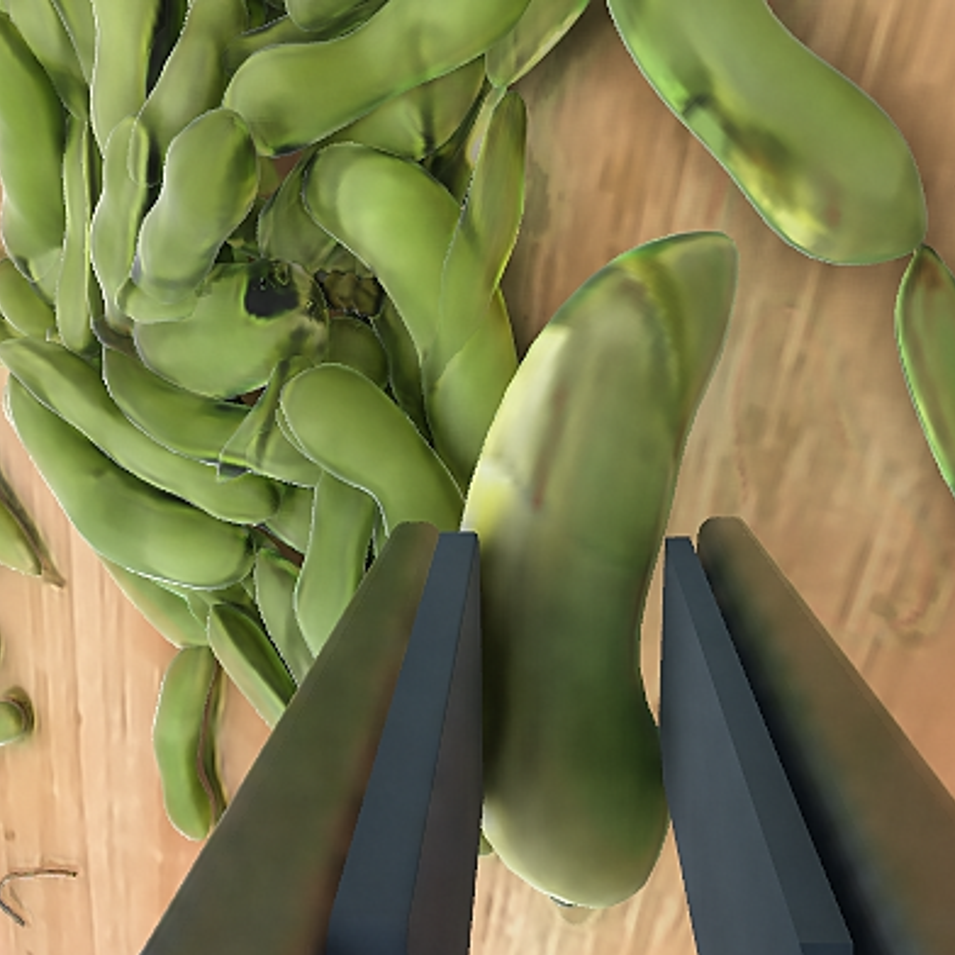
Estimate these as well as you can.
### How should I move, left or right, to get my gripper in line with the green edamame pod at column 829, row 181?
a. right
b. left
a

